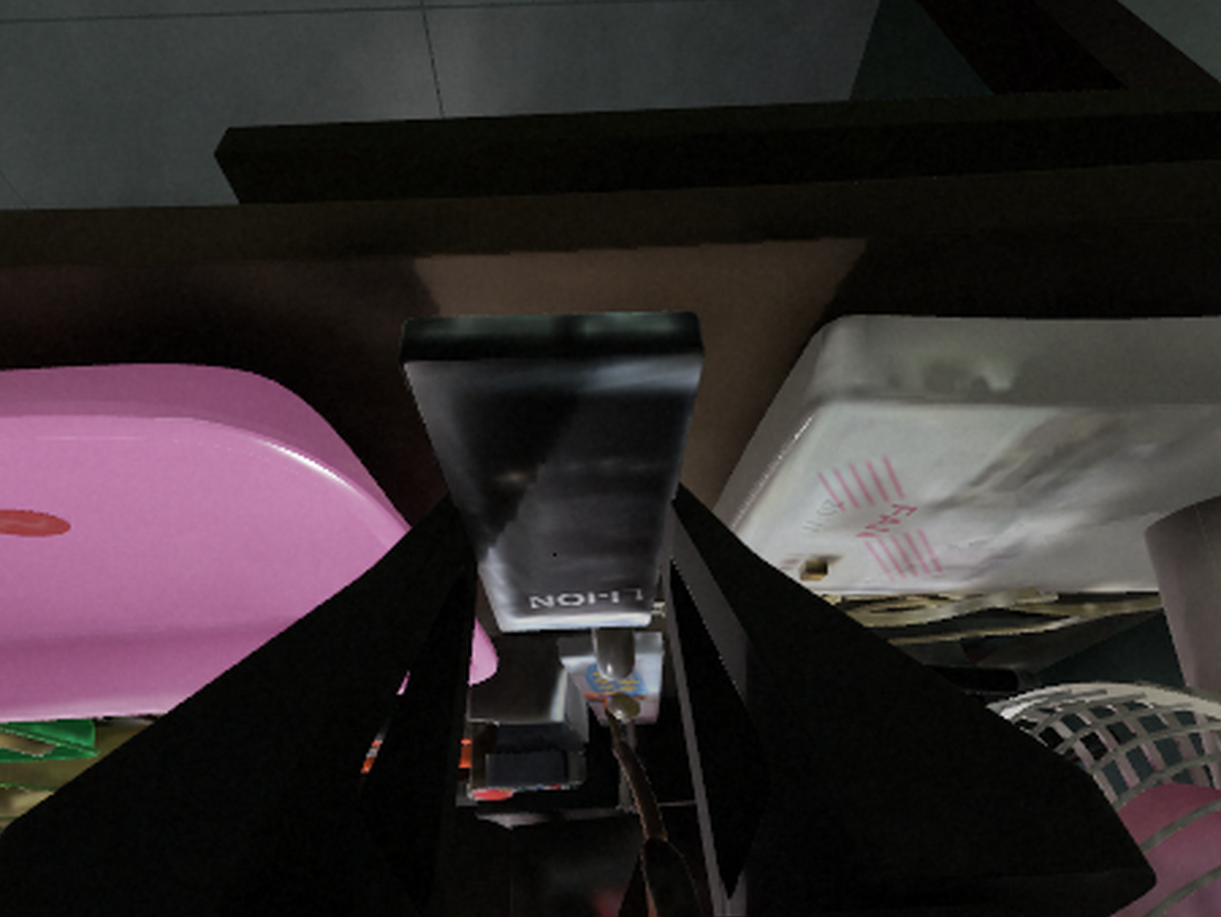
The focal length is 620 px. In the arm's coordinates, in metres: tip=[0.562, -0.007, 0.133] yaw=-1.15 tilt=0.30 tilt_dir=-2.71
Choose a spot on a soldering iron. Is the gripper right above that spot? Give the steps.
Soldering iron: pixel (674, 896)
Spot straight below the gripper: (561, 300)
Offset right in the image ≈ 0.039 m
Offset up in the image ≈ -0.239 m
Image right, in the arm's axes = (cos(yaw), sin(yaw)) = (cos(-1.15), sin(-1.15)) = (0.408, -0.913)
Image up, in the arm's axes = (-sin(yaw), cos(yaw)) = (0.913, 0.408)
Move = offset right * image right + offset up * image up = 0.039 * (0.408, -0.913) + (-0.239) * (0.913, 0.408) = (-0.202, -0.133) m
Target = tip + move = (0.562, -0.007) + (-0.202, -0.133) = (0.360, -0.140) m
Distance to move = sqrt((-0.202)^2 + (-0.133)^2) = 0.242 m
Lined up (within 0.02 m)? 0.242 >= 0.02, so no
